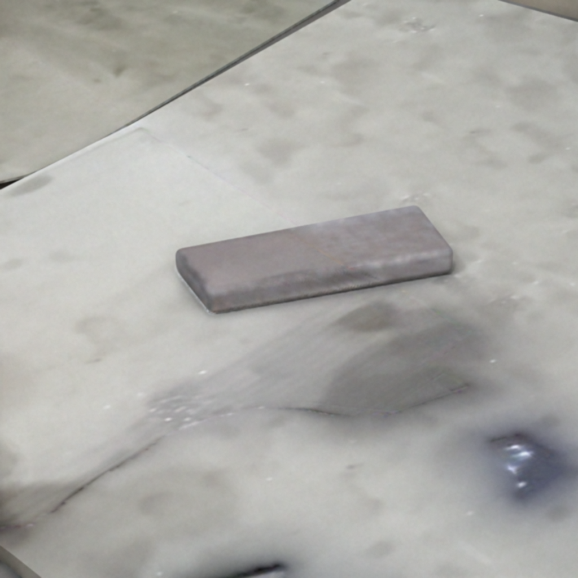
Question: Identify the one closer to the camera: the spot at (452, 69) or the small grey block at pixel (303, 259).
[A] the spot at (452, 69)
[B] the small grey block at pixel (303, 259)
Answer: B

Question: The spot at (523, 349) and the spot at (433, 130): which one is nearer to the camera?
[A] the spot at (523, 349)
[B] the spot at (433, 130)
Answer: A

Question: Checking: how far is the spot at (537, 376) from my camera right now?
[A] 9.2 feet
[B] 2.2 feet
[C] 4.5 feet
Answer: C

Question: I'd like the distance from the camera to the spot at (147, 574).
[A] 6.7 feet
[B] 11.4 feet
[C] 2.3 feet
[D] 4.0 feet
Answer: D

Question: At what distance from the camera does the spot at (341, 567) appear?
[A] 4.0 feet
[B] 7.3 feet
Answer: A

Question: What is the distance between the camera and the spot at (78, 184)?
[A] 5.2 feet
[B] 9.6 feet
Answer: A

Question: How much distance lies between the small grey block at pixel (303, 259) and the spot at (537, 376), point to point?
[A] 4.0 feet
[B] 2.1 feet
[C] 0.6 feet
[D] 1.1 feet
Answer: C

